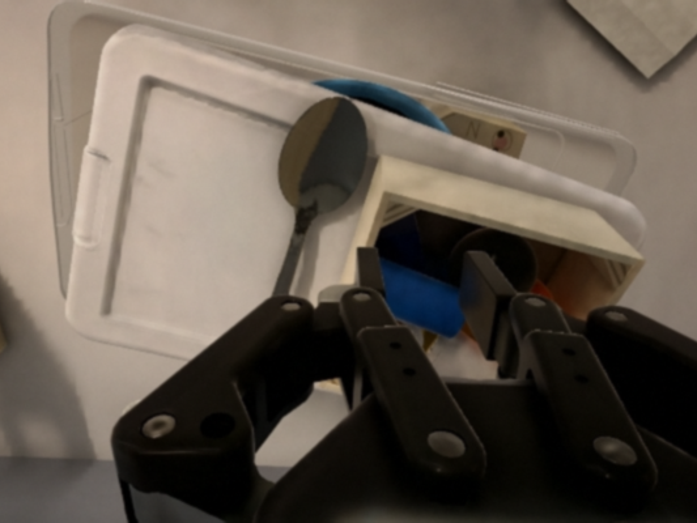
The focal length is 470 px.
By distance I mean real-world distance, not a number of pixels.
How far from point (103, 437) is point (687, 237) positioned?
0.651 meters

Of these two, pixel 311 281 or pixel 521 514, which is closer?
pixel 521 514

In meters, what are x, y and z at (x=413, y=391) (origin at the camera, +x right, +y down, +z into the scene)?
(0.011, 0.023, 0.083)

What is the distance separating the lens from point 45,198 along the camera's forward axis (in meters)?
0.395

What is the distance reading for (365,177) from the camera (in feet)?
0.925

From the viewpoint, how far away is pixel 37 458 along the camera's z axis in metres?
0.558

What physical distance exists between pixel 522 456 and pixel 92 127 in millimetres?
269

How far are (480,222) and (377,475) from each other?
0.563 feet

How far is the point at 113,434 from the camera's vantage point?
77 millimetres

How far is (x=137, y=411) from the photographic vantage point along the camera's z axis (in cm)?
8.1

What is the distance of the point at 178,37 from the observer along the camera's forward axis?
0.250 metres

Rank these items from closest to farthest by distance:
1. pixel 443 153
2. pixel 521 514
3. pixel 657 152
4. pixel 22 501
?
pixel 521 514, pixel 443 153, pixel 657 152, pixel 22 501

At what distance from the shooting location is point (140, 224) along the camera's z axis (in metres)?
0.287

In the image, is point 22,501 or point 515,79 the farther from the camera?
point 22,501

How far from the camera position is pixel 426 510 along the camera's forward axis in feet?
0.227

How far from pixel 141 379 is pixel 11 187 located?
23.3 centimetres

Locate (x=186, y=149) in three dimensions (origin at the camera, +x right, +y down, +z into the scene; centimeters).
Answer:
(-9.5, -6.5, 27.0)
